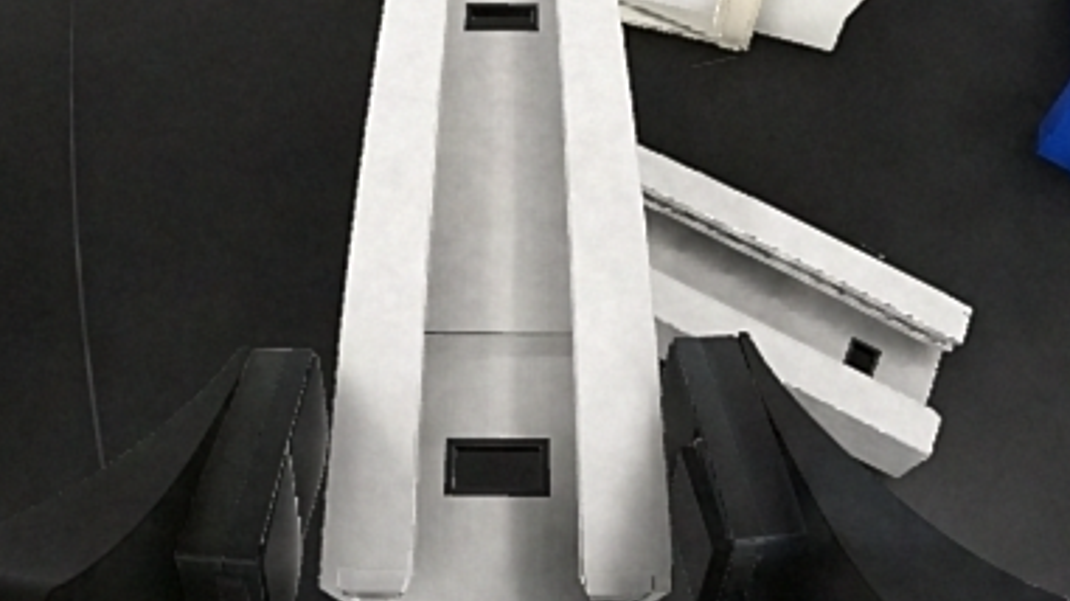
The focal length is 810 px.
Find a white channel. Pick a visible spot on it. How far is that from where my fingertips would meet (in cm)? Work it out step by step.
Where the fingertips would meet: at (494, 385), depth ≈ 12.3 cm
White channel: at (529, 178), depth ≈ 15.7 cm
Ahead = object depth - fingertip depth = 15.7 - 12.3 = 3.4 cm
Right of the fingertips ≈ 0.6 cm
Down from the fingertips ≈ -3.5 cm
Distance = √(ahead² + right² + down²) = √(3.4² + 0.6² + (-3.5)²) = 4.9 cm
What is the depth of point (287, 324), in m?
0.221
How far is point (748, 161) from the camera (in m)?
0.252
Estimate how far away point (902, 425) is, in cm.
18.2
